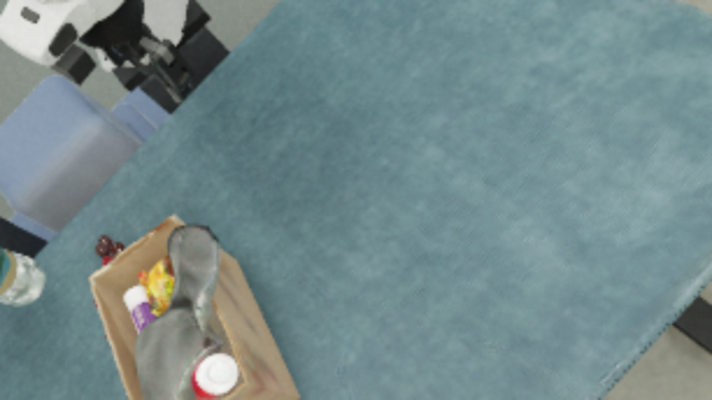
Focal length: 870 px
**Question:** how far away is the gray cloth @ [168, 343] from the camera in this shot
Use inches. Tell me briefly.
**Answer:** Estimated at 37.2 inches.

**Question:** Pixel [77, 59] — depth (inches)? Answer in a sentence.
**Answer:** Pixel [77, 59] sits about 29.5 inches away.

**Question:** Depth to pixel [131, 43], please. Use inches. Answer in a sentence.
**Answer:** It's 32.1 inches away.

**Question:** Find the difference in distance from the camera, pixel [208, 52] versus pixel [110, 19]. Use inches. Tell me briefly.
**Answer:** 22.8 inches.

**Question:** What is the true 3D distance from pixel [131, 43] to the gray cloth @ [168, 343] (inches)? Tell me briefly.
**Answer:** Around 13.1 inches, point to point.

